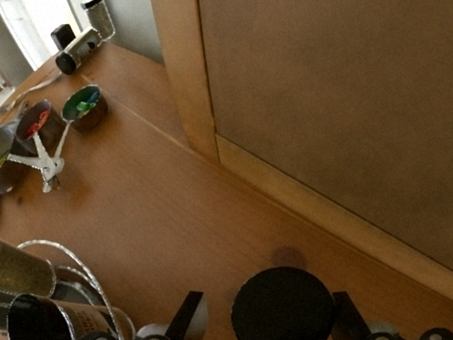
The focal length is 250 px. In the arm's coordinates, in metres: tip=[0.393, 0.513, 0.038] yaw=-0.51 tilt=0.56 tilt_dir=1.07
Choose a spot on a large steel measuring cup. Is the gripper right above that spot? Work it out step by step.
Large steel measuring cup: at (2, 178)
Spot straight below the gripper: (265, 301)
Gap right in the image: about -0.330 m
Gap up in the image: about 0.081 m
Image right, in the arm's axes = (cos(yaw), sin(yaw)) = (cos(-0.51), sin(-0.51)) = (0.873, -0.488)
Image up, in the arm's axes = (-sin(yaw), cos(yaw)) = (0.488, 0.873)
Move = gap right * image right + gap up * image up = -0.330 * (0.873, -0.488) + 0.081 * (0.488, 0.873) = (-0.249, 0.232) m
New position = tip + move = (0.393, 0.513) + (-0.249, 0.232) = (0.144, 0.745) m
Distance to move = sqrt((-0.249)^2 + 0.232^2) = 0.340 m
Lined up (within 0.02 m)? 0.340 >= 0.02, so no
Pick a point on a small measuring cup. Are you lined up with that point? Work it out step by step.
Small measuring cup: at (78, 124)
Spot straight below the gripper: (265, 301)
Gap right in the image: about -0.223 m
Gap up in the image: about 0.165 m
Image right, in the arm's axes = (cos(yaw), sin(yaw)) = (cos(-0.51), sin(-0.51)) = (0.873, -0.488)
Image up, in the arm's axes = (-sin(yaw), cos(yaw)) = (0.488, 0.873)
Move = gap right * image right + gap up * image up = -0.223 * (0.873, -0.488) + 0.165 * (0.488, 0.873) = (-0.114, 0.253) m
New position = tip + move = (0.393, 0.513) + (-0.114, 0.253) = (0.279, 0.766) m
Distance to move = sqrt((-0.114)^2 + 0.253^2) = 0.277 m
Lined up (within 0.02 m)? 0.277 >= 0.02, so no
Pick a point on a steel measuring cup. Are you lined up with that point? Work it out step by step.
Steel measuring cup: at (38, 139)
Spot straight below the gripper: (265, 301)
Gap right in the image: about -0.270 m
Gap up in the image: about 0.135 m
Image right, in the arm's axes = (cos(yaw), sin(yaw)) = (cos(-0.51), sin(-0.51)) = (0.873, -0.488)
Image up, in the arm's axes = (-sin(yaw), cos(yaw)) = (0.488, 0.873)
Move = gap right * image right + gap up * image up = -0.270 * (0.873, -0.488) + 0.135 * (0.488, 0.873) = (-0.170, 0.250) m
New position = tip + move = (0.393, 0.513) + (-0.170, 0.250) = (0.223, 0.763) m
Distance to move = sqrt((-0.170)^2 + 0.250^2) = 0.302 m
Lined up (within 0.02 m)? 0.302 >= 0.02, so no
